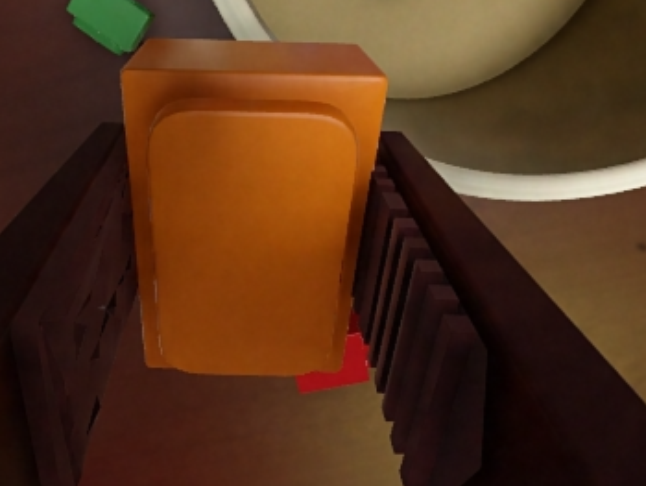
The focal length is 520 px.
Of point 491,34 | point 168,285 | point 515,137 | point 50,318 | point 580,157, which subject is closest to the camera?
point 50,318

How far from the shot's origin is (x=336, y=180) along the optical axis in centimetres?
6.3

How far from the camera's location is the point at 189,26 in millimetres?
233

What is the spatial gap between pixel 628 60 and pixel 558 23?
0.062 meters

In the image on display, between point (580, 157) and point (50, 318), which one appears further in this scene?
point (580, 157)

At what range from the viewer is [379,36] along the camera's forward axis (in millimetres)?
233

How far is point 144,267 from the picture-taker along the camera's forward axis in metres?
0.071

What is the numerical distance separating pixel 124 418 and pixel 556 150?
0.943 feet

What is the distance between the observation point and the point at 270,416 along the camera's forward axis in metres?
0.334

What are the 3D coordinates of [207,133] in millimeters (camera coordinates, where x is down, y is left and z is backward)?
(-13, 13, -58)

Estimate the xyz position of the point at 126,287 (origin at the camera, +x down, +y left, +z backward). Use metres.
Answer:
(0.006, 0.026, -0.067)

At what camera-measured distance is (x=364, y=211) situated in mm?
71

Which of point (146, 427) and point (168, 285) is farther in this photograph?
point (146, 427)

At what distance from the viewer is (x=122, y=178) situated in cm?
6.1

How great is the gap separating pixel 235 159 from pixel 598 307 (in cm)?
31.3

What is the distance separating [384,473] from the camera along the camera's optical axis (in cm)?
36.3

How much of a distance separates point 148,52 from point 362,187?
0.108 ft
